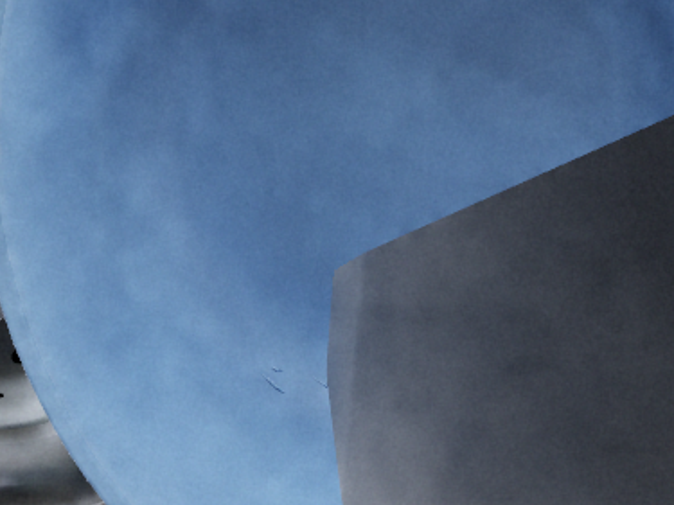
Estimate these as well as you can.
(1) What's the depth of the spot at pixel (142,417) in this frame, in inches? Round it.
Solution: 7 in
(2) Taking 3.8 in as the threshold, is the spot at pixel (0,374) beyond it from the camera? Yes or no?
Solution: yes
(3) Is the spot at pixel (76,423) further back in the scene than the spot at pixel (295,124)? Yes or no?
Solution: no
(4) whats closer to the camera the spot at pixel (54,232) or the spot at pixel (200,13)
Solution: the spot at pixel (54,232)
(5) Report the point-to-point distance between the spot at pixel (76,423) and the spot at pixel (338,189). (Unit: inches) Round it.
Solution: 3 in
